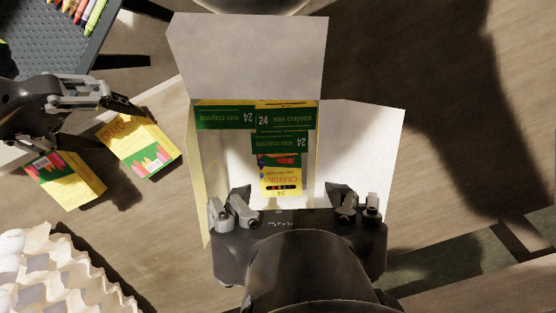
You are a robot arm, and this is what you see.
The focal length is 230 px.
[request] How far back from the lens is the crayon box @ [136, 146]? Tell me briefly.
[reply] The camera depth at the crayon box @ [136, 146] is 347 mm.
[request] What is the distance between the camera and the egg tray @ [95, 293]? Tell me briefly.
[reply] The depth of the egg tray @ [95, 293] is 439 mm.
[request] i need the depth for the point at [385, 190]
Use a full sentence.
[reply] Relative to the camera, the point at [385, 190] sits at a depth of 239 mm.
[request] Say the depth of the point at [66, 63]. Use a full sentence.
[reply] In camera coordinates, the point at [66, 63] has a depth of 398 mm.
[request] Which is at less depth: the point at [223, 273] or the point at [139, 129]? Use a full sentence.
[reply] The point at [223, 273] and the point at [139, 129] differ in depth, and the closer of them is the point at [223, 273].
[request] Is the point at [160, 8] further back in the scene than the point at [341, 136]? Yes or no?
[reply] Yes
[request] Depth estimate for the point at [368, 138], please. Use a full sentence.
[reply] From the viewpoint of this photo, the point at [368, 138] is 231 mm away.
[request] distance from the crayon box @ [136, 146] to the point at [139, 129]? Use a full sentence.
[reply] As the crow flies, the crayon box @ [136, 146] to the point at [139, 129] is 28 mm.
